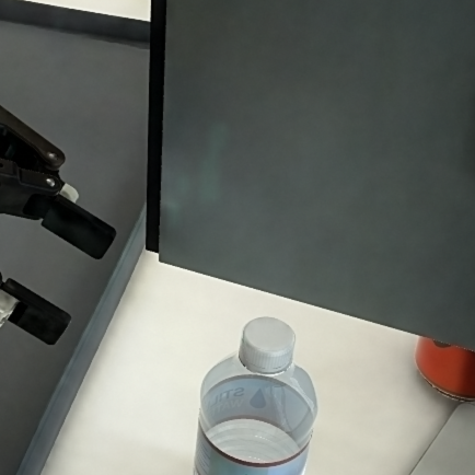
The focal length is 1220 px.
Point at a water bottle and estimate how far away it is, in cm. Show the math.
Position in the image: (259, 433)
Edge pixels: (198, 420), (312, 431)
Span in the image = sqrt((312 - 198)^2 + (431 - 420)^2) = 115 px
True span: about 6.0 cm
Distance = focal length * true span / span in the image = 1220 * 6.0 / 115 = 63.7 cm
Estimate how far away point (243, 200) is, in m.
0.727
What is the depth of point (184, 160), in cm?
72.6
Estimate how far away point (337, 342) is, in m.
0.878
